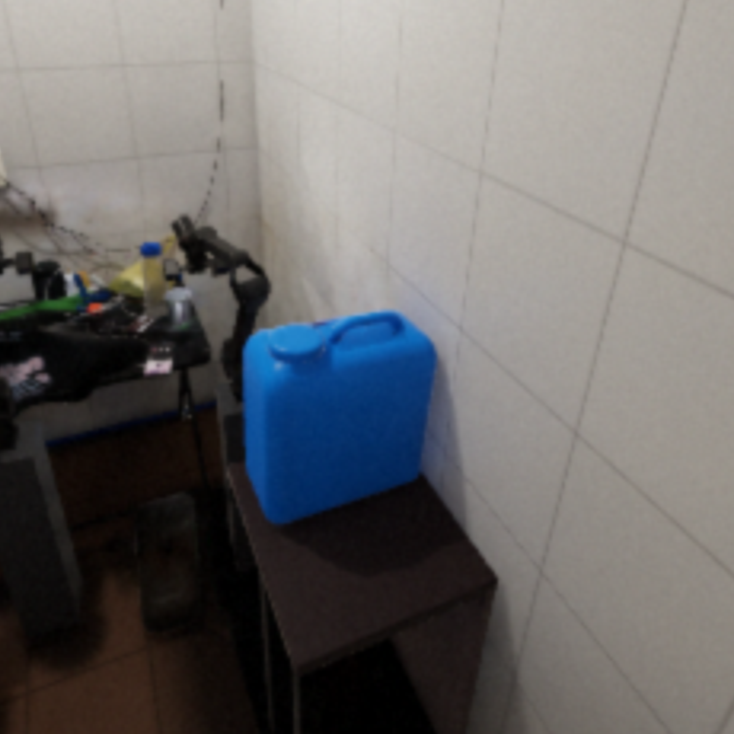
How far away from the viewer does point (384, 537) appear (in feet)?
4.197

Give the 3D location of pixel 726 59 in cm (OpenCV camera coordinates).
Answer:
(34.8, -30.8, 54.5)

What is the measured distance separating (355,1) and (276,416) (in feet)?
2.888

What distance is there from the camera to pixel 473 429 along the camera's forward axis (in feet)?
3.846

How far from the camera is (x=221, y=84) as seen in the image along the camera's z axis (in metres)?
1.870

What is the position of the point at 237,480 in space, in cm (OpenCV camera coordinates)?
(-29.6, 22.1, 137.4)

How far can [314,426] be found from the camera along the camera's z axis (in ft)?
3.763

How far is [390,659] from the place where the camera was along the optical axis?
1822mm

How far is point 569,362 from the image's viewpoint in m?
0.877

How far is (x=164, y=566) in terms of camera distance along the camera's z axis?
1.875m

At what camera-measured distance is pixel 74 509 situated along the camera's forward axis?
7.083ft

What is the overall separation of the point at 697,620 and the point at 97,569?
1750mm

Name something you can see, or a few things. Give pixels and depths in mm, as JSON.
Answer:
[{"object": "blue plastic container", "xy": [314, 413], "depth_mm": 1127}]
